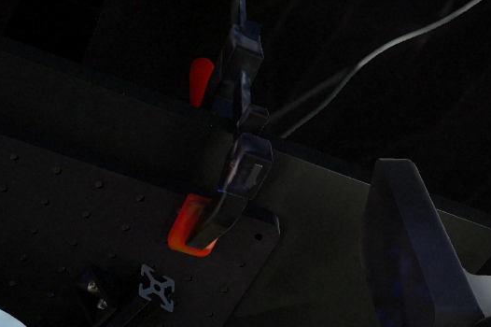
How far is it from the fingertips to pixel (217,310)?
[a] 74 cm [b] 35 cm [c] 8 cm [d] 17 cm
[b] 35 cm

